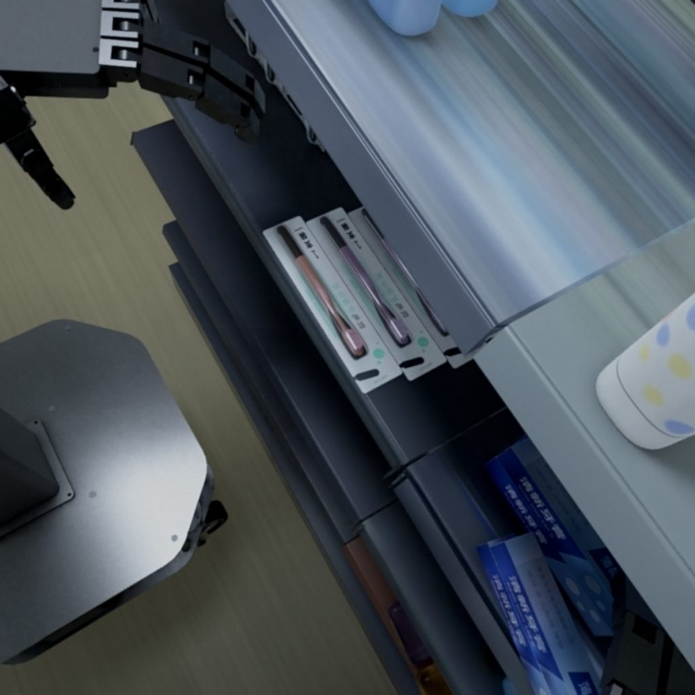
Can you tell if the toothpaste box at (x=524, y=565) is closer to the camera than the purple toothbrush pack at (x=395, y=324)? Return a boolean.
true
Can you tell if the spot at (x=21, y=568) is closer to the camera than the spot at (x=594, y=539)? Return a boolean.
false
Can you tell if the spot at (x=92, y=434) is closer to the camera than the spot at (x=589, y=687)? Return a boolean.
false
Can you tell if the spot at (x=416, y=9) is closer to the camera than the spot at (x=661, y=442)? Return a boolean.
false
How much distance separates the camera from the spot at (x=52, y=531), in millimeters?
1128
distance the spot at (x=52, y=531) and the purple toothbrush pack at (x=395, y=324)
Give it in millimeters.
813
